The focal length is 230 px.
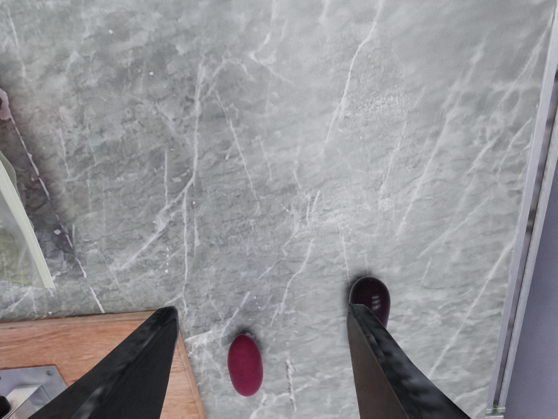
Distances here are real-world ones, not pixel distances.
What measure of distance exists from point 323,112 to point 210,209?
0.502ft

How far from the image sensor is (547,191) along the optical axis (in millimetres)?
252

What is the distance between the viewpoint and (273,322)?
293 mm

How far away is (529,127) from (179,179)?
1.144ft

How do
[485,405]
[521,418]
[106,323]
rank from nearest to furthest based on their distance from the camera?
[106,323], [485,405], [521,418]

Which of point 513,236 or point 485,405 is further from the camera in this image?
point 485,405

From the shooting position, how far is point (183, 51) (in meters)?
0.204

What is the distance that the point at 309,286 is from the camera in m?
0.276

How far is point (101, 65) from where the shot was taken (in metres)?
0.208

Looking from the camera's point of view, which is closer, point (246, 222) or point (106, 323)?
point (246, 222)

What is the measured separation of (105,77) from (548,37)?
39.3cm

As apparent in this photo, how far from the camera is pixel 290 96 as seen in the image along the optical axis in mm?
213

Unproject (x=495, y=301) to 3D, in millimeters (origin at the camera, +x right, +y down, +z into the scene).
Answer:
(264, 113, 278)

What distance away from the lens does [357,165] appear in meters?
0.231

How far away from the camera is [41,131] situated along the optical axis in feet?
0.743

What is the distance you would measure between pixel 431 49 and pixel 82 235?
1.321ft

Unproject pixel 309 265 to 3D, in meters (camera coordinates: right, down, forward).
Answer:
(0.036, 0.066, 0.267)
